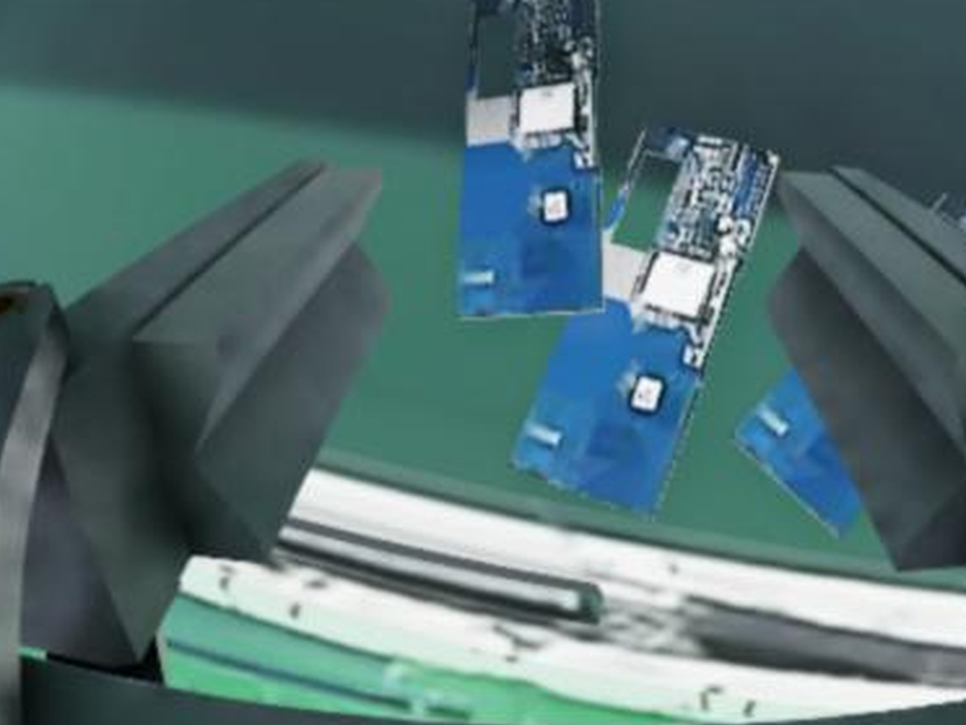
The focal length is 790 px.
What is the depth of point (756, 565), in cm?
17.8
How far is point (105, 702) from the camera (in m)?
0.02
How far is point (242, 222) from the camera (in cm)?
7.7
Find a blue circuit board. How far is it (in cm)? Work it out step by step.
Position in the image: (533, 216)
Endpoints: (464, 148), (597, 148)
Size in pixels = 597 - 464 = 133 px
Real size ≈ 3.6 cm
Depth = focal length × real size / size in pixels = 790 × 3.6 / 133 = 21.4 cm
